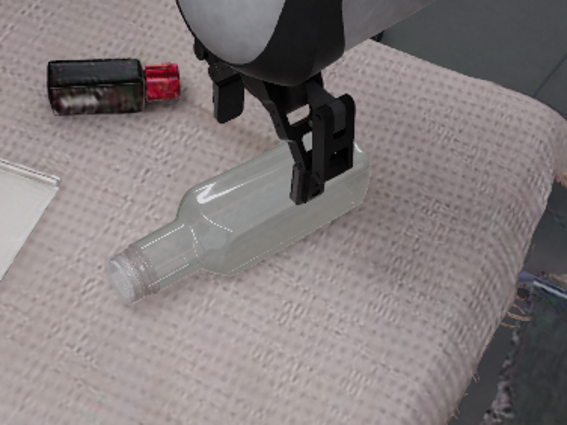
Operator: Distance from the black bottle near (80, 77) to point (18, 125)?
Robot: 65 millimeters
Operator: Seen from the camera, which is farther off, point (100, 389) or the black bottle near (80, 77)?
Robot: the black bottle near (80, 77)
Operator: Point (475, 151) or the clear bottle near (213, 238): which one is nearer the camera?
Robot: the clear bottle near (213, 238)
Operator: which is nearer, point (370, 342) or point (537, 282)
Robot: point (370, 342)
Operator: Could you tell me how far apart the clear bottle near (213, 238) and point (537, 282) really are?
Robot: 962 millimeters
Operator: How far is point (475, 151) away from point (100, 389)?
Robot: 369 millimeters
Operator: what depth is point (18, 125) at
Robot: 930 millimeters
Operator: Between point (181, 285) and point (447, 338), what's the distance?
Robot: 196 millimeters
